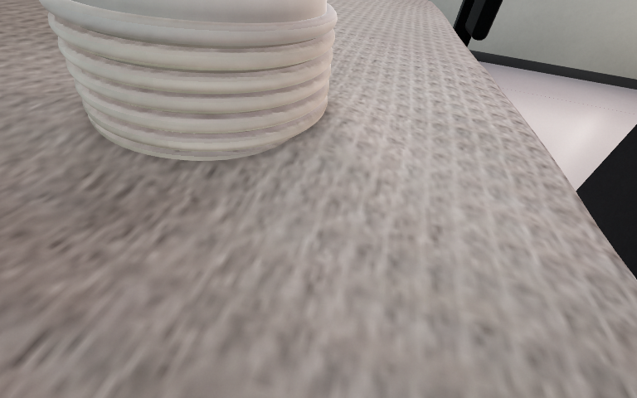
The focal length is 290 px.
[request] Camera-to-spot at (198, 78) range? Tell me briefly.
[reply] That's 6.2 centimetres.
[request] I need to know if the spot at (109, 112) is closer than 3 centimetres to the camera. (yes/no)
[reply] No
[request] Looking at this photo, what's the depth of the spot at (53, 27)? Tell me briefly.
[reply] 6.4 centimetres.
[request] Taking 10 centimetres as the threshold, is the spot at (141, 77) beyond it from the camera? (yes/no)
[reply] No
